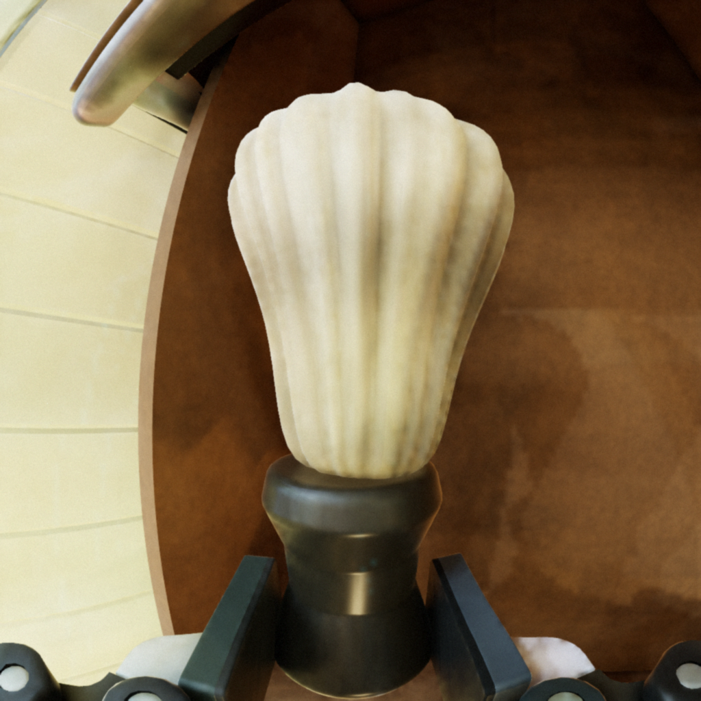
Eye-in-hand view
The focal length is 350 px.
(1) Estimate the distance from the camera to the surface at (x=536, y=502).
Solution: Looking through the camera, the surface at (x=536, y=502) is about 8.5 centimetres away.
(2) Estimate the distance from the camera to the shaving brush at (x=357, y=215).
Solution: Looking through the camera, the shaving brush at (x=357, y=215) is about 3.7 centimetres away.
(3) Estimate the distance from the camera to the surface at (x=179, y=163).
Solution: Looking through the camera, the surface at (x=179, y=163) is about 7.4 centimetres away.
(4) Estimate the distance from the camera to the surface at (x=563, y=572).
Solution: Looking through the camera, the surface at (x=563, y=572) is about 7.6 centimetres away.
(5) Estimate the distance from the camera to the surface at (x=623, y=578).
Solution: Looking through the camera, the surface at (x=623, y=578) is about 6.5 centimetres away.
(6) Estimate the distance from the camera to the surface at (x=573, y=165).
Solution: Looking through the camera, the surface at (x=573, y=165) is about 8.5 centimetres away.
(7) Find the depth of the surface at (x=643, y=355).
Solution: Seen from the camera, the surface at (x=643, y=355) lies at a depth of 7.3 centimetres.
(8) If you stretched a string from the surface at (x=573, y=165) straight to the shaving brush at (x=357, y=215), how long would it be?
Solution: As the crow flies, the surface at (x=573, y=165) to the shaving brush at (x=357, y=215) is 9.8 centimetres.
